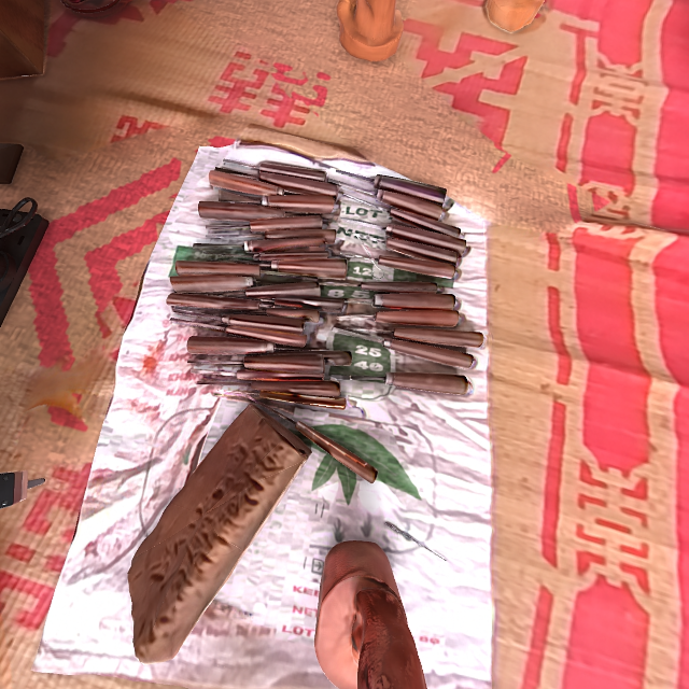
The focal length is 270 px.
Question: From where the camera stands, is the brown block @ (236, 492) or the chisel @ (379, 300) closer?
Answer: the brown block

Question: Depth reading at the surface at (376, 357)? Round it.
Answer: 14 inches

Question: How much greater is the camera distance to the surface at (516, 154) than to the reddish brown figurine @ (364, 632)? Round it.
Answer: 10 inches

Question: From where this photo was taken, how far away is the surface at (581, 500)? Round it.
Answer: 13 inches

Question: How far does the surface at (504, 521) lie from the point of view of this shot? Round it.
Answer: 13 inches

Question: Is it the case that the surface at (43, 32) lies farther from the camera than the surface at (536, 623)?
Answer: yes

